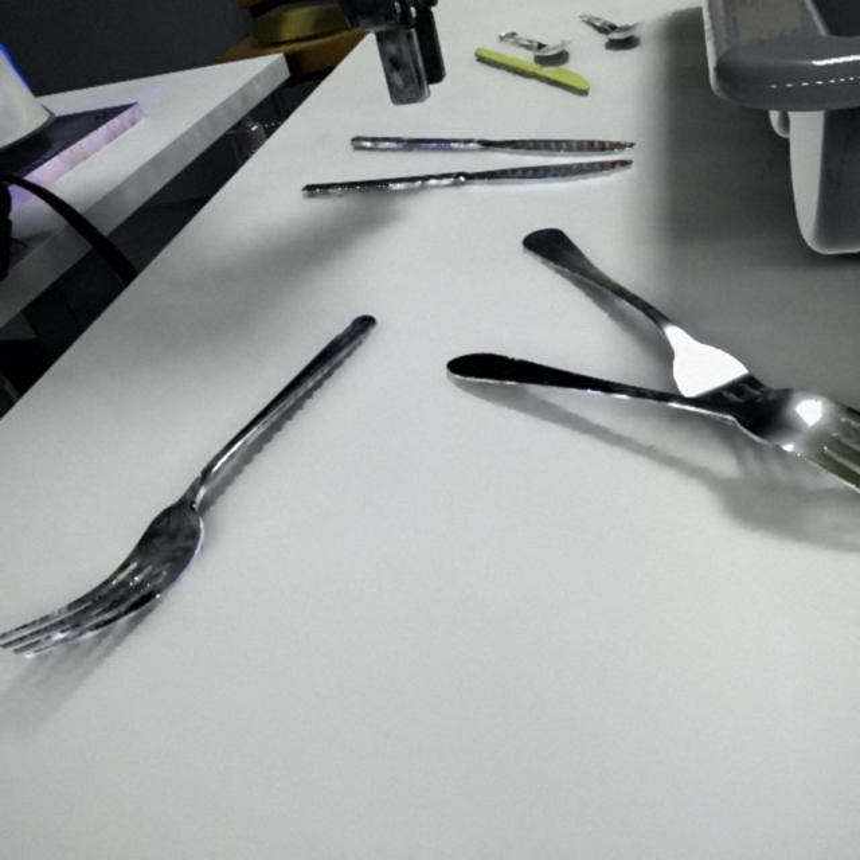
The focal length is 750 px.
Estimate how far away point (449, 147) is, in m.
0.51
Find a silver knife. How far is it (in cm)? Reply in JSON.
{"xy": [423, 182], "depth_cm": 46.8}
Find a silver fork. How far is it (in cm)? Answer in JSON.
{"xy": [178, 520], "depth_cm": 26.7}
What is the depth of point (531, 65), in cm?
59.7
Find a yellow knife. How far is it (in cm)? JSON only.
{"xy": [578, 82], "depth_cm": 54.9}
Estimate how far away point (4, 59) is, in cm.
59.5
